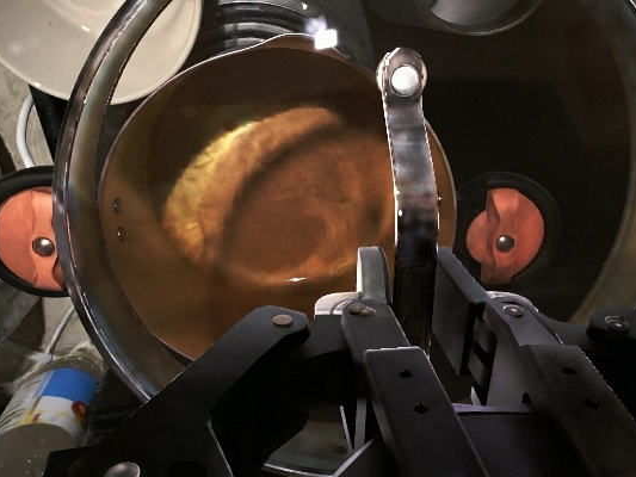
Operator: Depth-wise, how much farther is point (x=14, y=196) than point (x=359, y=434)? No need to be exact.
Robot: 21 cm
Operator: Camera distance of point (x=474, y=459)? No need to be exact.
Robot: 8 cm
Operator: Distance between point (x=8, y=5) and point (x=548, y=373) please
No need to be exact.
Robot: 42 cm
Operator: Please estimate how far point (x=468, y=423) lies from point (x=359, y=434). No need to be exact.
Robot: 2 cm
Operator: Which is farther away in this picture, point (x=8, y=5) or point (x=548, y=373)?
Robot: Point (x=8, y=5)
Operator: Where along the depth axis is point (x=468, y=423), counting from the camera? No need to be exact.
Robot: 10 cm
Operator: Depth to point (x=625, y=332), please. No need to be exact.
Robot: 11 cm
